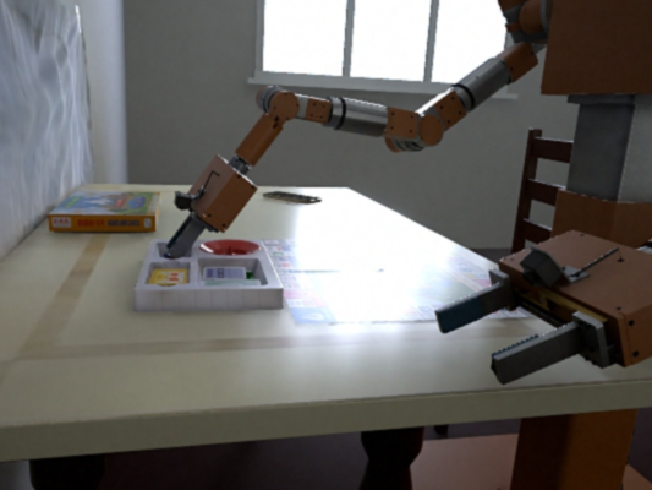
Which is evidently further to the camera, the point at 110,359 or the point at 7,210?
the point at 7,210

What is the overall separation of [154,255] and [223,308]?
0.21 m

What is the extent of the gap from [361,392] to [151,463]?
1263 mm

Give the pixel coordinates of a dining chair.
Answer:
(563, 154)

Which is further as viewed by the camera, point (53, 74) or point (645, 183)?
point (53, 74)

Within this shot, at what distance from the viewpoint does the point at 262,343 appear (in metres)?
0.63

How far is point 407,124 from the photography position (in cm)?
100.7

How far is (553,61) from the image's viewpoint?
97.7 centimetres

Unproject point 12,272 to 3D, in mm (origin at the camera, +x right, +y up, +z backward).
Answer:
(-475, -42, -817)

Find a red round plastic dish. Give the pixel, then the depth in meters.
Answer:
[225, 245], 0.955 meters

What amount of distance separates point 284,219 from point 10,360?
0.82 m

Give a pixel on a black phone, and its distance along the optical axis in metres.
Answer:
(292, 197), 1.569 metres

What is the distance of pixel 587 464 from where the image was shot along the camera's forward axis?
0.99 meters

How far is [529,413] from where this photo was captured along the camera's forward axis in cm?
57.8

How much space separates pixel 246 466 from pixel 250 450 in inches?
3.02

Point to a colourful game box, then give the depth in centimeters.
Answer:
(131, 207), 115.3 centimeters

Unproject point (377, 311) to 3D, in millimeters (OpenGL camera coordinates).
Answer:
(69, -90, -748)

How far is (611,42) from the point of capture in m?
0.85

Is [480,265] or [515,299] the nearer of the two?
[515,299]

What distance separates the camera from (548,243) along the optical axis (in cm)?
55.6

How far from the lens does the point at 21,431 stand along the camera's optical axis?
0.45 metres
